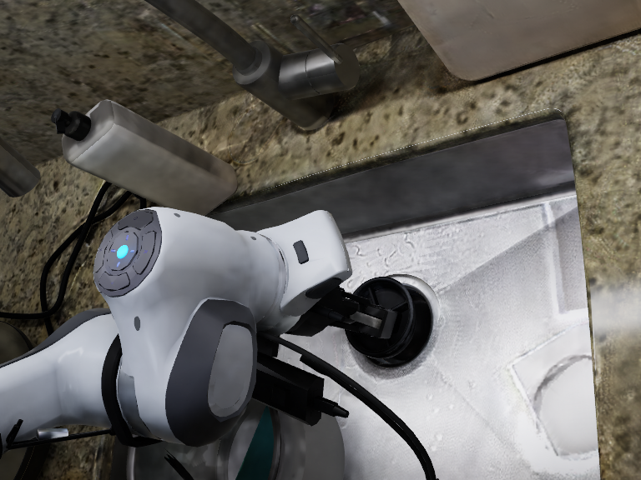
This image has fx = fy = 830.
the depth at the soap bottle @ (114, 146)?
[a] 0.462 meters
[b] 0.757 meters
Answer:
[b]
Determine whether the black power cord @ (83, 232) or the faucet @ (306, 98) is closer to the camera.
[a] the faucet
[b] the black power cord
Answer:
[a]
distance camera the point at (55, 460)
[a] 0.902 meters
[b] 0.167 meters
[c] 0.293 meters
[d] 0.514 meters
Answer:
[a]
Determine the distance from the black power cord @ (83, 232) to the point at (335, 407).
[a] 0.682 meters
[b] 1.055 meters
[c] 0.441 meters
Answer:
[c]
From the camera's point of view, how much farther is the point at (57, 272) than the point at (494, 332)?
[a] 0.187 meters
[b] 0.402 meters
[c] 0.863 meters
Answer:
[a]
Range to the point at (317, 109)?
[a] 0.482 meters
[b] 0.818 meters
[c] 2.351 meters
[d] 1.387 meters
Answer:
[b]
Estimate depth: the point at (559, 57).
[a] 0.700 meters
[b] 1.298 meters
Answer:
[a]
